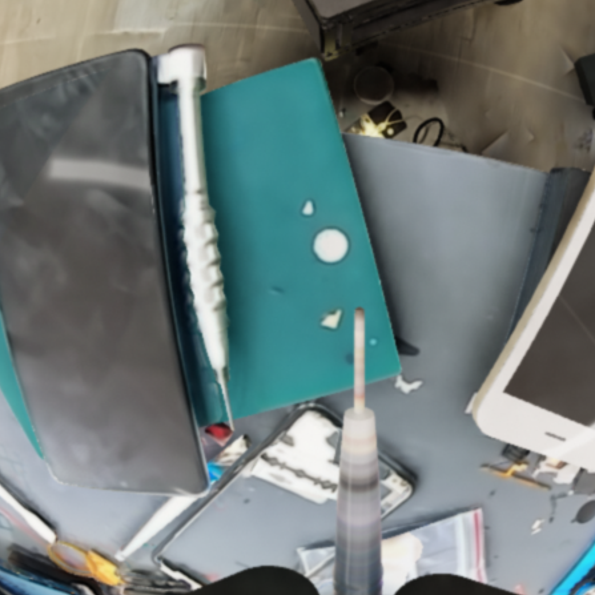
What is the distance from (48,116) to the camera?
0.119m

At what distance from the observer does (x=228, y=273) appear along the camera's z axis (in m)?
0.139

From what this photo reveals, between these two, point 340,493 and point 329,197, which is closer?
point 340,493

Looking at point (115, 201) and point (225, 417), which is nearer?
point (115, 201)

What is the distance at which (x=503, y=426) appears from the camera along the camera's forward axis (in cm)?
14.2

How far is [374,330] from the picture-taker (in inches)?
5.58

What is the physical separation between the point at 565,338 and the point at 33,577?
328 millimetres

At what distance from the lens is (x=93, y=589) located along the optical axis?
0.209 meters

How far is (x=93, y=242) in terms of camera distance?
5.10 inches

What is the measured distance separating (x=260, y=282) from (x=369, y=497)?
7.9 cm

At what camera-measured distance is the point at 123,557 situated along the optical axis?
0.643 feet

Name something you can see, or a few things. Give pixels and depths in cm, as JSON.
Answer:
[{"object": "silver screwdriver", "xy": [209, 286], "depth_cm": 13.0}, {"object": "black phone", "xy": [124, 372], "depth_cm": 14.0}, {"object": "grey screwdriver", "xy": [362, 546], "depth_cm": 8.0}]

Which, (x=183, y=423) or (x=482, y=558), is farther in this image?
(x=482, y=558)

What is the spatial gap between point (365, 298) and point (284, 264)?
0.028 metres

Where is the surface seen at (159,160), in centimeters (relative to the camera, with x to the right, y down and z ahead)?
(-4.3, -4.2, 12.5)

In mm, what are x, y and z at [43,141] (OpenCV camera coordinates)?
(-85, -51, 122)

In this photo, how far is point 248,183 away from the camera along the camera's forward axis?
0.430 ft

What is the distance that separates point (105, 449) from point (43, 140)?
112mm
